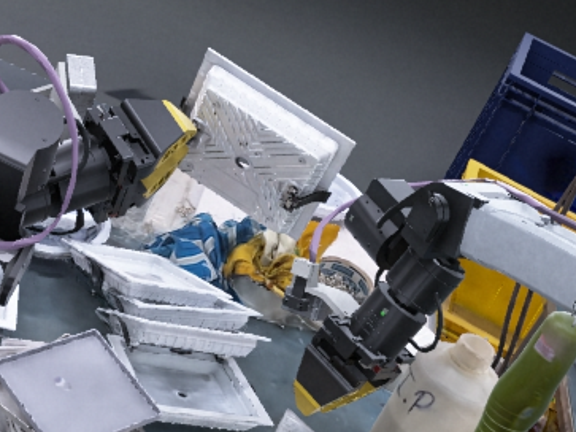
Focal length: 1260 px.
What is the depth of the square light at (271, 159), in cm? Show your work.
Physical size: about 15.4 cm
Endpoints: (181, 101), (328, 196)
Size in the image = sqrt((328 - 181)^2 + (196 - 101)^2) = 175 px
Distance from the camera = focal length * physical size / size in the image = 1260 * 15.4 / 175 = 110.9 cm
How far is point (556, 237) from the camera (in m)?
1.031
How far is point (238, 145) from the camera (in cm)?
107.3
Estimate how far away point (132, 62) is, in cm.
307.7
